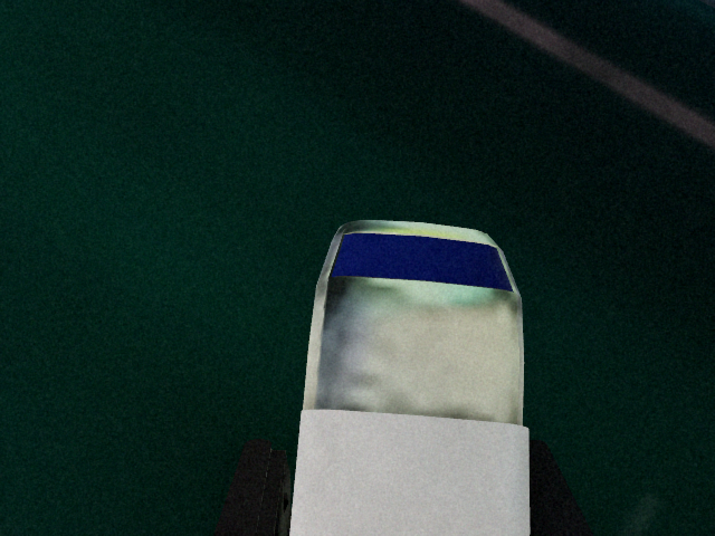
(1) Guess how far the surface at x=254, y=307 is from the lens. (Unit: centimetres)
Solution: Maybe 17.2 centimetres.
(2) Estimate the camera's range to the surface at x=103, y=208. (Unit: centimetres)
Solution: The surface at x=103, y=208 sits about 18.2 centimetres away.
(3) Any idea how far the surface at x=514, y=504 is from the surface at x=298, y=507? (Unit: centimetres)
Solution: About 2.5 centimetres, straight-line.
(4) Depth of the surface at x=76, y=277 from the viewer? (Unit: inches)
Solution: The surface at x=76, y=277 sits about 6.9 inches away.
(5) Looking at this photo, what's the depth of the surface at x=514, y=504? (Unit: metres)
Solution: Roughly 0.078 metres.
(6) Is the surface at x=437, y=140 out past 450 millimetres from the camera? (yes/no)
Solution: no
